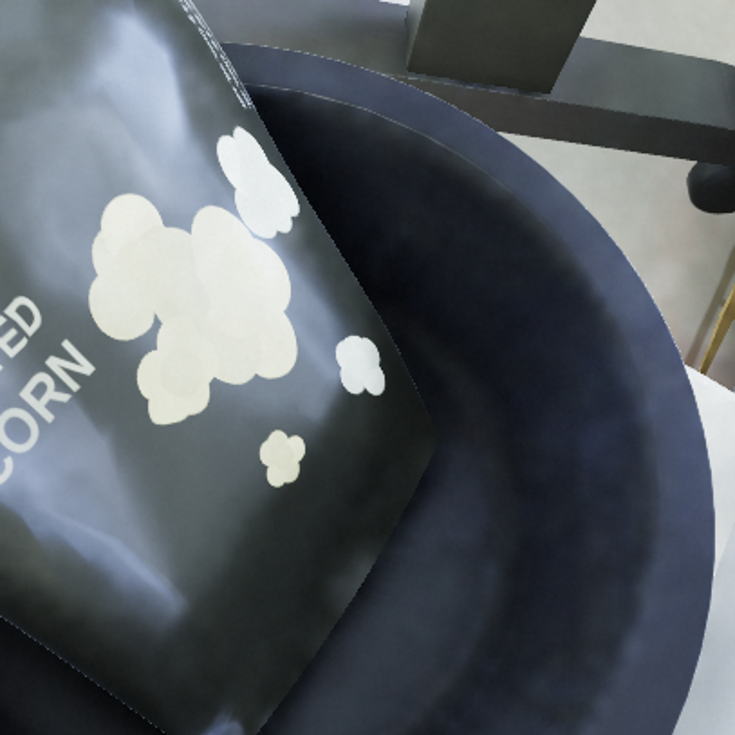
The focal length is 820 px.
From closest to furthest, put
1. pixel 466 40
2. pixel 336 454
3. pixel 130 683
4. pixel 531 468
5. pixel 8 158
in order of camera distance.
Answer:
pixel 8 158 < pixel 130 683 < pixel 336 454 < pixel 531 468 < pixel 466 40

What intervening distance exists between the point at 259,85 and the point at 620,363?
0.319 feet

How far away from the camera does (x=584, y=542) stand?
6.83 inches

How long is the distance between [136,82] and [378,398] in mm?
79

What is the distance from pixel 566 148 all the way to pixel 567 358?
61.0 centimetres

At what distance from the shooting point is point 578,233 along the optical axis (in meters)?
0.179

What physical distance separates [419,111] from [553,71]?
16.85 inches

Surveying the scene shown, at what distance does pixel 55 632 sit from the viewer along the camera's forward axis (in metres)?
0.147

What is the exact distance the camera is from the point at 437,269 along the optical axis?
207mm

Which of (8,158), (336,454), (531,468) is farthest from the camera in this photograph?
(531,468)

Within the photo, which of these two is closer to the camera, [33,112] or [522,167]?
[33,112]

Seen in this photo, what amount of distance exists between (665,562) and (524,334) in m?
0.066

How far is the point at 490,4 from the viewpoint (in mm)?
521

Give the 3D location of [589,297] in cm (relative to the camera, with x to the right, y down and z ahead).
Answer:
(4.8, -1.5, 17.4)

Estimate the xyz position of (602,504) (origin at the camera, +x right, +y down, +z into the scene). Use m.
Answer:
(0.049, 0.029, 0.170)

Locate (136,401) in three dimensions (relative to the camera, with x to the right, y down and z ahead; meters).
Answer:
(-0.040, 0.006, 0.145)

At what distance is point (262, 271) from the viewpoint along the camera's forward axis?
16.2cm

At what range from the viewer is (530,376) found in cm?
19.8

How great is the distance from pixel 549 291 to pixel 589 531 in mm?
53

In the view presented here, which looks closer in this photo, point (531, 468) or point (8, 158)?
point (8, 158)

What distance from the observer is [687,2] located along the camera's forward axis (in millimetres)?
868

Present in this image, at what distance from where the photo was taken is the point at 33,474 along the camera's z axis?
13.8cm

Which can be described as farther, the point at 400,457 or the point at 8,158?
the point at 400,457
